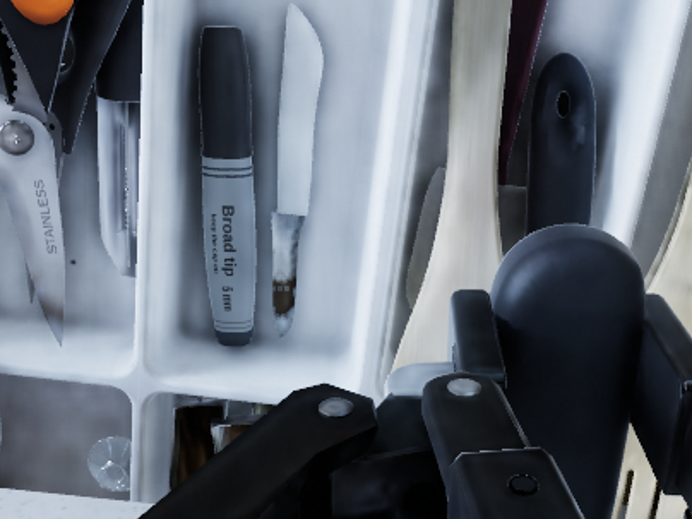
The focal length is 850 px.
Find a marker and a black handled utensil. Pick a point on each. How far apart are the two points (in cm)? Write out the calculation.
Marker: at (223, 201), depth: about 36.2 cm
Black handled utensil: at (550, 184), depth: about 34.7 cm
Offset in the image plane: about 13.7 cm
Depth offset = 36.2 - 34.7 = 1.5 cm
Distance = sqrt(offset in the image plane^2 + depth offset^2) = sqrt(13.7^2 + 1.5^2) = 13.8 cm
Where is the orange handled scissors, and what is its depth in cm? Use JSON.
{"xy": [28, 23], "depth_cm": 30.6}
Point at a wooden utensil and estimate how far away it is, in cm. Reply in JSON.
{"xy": [682, 273], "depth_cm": 34.2}
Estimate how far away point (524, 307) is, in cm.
14.9
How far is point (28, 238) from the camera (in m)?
0.34
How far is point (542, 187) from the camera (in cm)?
34.8
